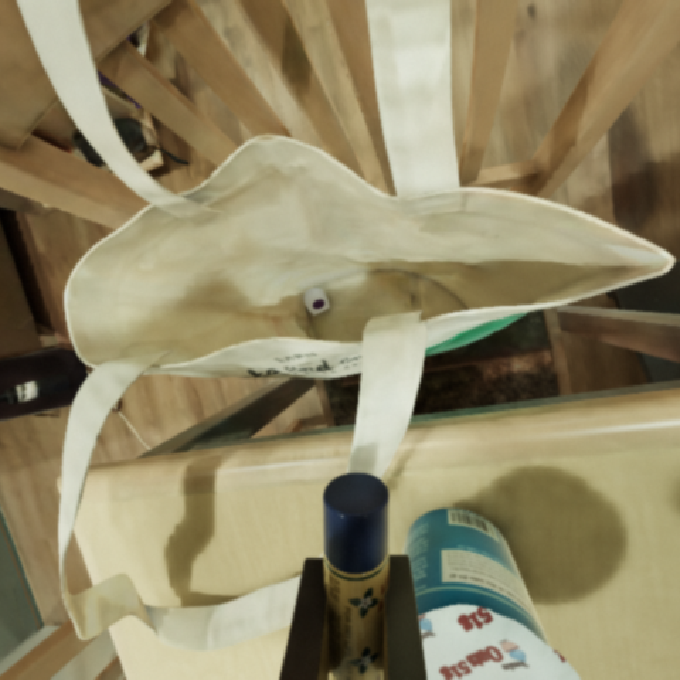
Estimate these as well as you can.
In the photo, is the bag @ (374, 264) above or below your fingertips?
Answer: above
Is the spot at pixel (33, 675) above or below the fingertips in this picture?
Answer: below
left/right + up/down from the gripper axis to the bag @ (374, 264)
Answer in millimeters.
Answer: 17 millimetres right / 124 millimetres up
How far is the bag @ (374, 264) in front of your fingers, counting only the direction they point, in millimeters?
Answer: 419 millimetres
